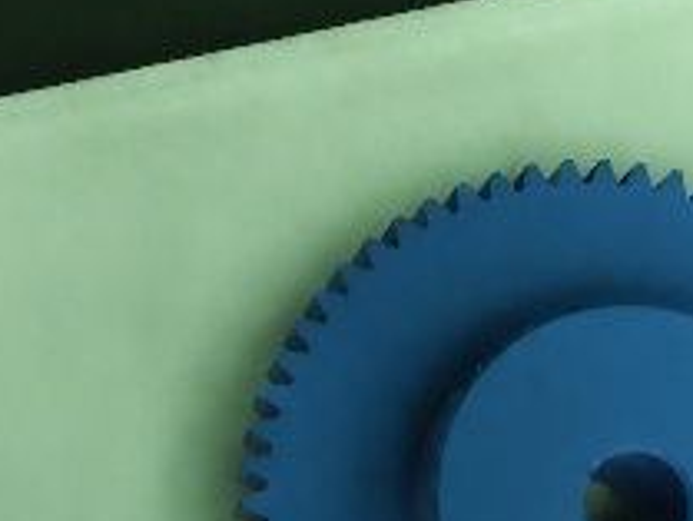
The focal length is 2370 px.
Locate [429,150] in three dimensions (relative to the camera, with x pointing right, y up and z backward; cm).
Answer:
(0.8, 1.0, -21.9)

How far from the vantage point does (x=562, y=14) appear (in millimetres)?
223

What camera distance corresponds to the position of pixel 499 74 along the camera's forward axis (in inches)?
8.70

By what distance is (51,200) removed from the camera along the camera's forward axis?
214 mm

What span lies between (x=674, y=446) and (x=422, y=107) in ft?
0.141

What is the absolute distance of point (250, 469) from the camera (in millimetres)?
201

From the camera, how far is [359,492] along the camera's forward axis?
0.661 feet

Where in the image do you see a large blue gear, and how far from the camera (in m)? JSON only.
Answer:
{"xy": [469, 330], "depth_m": 0.205}

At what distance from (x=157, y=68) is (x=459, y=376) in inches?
1.60

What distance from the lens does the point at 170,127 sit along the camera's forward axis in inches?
8.52

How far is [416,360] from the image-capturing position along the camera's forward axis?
0.671 ft

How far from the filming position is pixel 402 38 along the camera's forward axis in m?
0.221

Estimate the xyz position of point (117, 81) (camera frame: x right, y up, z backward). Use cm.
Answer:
(-2.1, 1.6, -21.7)
